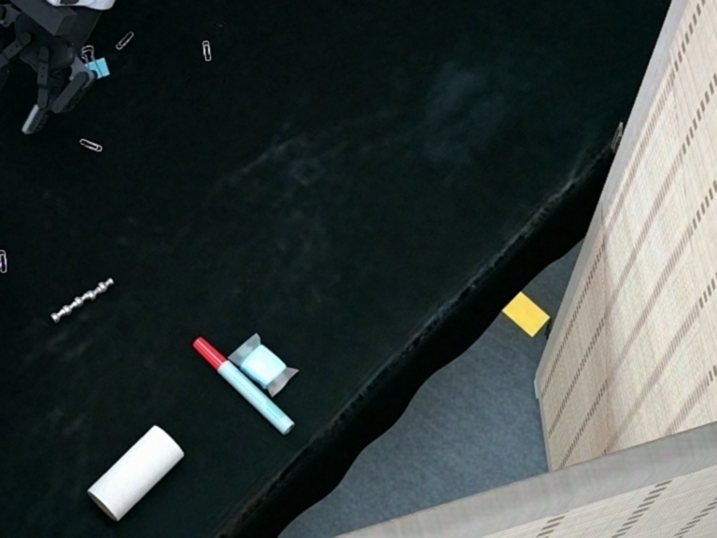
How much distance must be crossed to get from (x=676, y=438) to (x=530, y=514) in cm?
8.8

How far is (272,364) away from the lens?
1929 mm

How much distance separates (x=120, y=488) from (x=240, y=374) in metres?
0.187

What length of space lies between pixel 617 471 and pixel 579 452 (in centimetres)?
147.1

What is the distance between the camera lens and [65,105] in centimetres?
188.6

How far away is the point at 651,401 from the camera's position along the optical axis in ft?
6.408

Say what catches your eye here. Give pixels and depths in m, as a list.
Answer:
- white roll [111, 487]: 1.835 m
- wrapped eraser [272, 379]: 1.923 m
- marker [246, 386]: 1.913 m

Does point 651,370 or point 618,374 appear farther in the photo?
point 618,374

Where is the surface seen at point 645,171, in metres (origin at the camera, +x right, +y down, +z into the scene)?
(0.305, -0.104, 1.854)

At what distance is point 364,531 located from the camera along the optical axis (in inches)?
35.79

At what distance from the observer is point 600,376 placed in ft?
7.210

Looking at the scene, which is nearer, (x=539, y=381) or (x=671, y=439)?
(x=671, y=439)

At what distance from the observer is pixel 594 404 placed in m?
2.255

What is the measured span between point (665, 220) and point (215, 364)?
515 mm

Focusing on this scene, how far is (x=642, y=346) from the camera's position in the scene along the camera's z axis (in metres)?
1.962

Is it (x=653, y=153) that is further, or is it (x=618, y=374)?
(x=618, y=374)

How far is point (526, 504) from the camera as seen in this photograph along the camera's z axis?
92.0 cm

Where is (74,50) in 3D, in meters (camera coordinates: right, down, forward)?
(-0.305, -0.234, 1.873)
